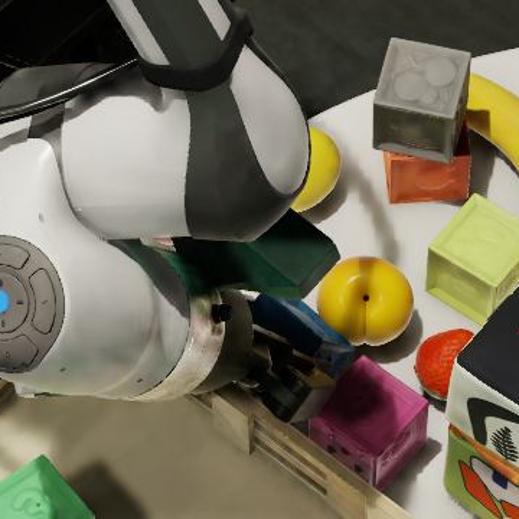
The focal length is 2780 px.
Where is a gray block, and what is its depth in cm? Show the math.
Pixel: (414, 84)
Edges: (409, 155), (432, 45)
Apparent size = √((432 − 409)² + (155 − 45)²) = 112 px
Physical size ≈ 7.5 cm
Distance = focal length × physical size / apparent size = 2780 × 7.5 / 112 = 186.2 cm
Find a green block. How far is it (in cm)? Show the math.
Pixel: (476, 248)
Edges: (452, 308), (511, 214)
Apparent size = √((511 − 452)² + (308 − 214)²) = 111 px
Physical size ≈ 7.5 cm
Distance = focal length × physical size / apparent size = 2780 × 7.5 / 111 = 187.8 cm
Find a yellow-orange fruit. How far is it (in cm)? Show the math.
Pixel: (359, 287)
Edges: (339, 334), (394, 265)
Apparent size = √((394 − 339)² + (334 − 265)²) = 88 px
Physical size ≈ 5.7 cm
Distance = focal length × physical size / apparent size = 2780 × 5.7 / 88 = 180.1 cm
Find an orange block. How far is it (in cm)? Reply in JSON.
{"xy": [454, 183], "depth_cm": 186.6}
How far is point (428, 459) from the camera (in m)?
1.771
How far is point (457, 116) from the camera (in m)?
1.813
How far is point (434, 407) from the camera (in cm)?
179.2
